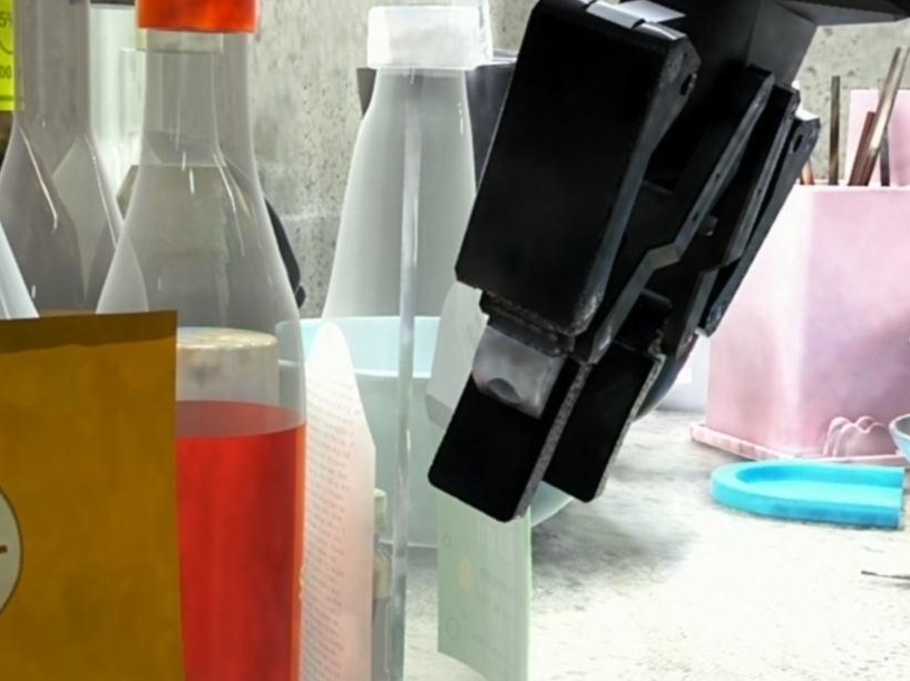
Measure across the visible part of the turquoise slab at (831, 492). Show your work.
Actual span ≈ 11.0 cm
Endpoints: (710, 482), (902, 498)
Span in pixels = √((902 - 710)² + (498 - 482)²) = 193 px
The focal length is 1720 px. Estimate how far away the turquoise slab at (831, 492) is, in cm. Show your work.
Distance from the camera = focal length × actual span / span in pixels = 1720 × 11.0 / 193 = 98.0 cm
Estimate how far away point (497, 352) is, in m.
0.344
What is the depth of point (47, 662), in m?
0.337
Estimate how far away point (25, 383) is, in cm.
32.6
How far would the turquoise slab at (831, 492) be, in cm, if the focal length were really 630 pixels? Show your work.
Distance from the camera = focal length × actual span / span in pixels = 630 × 11.0 / 193 = 35.9 cm
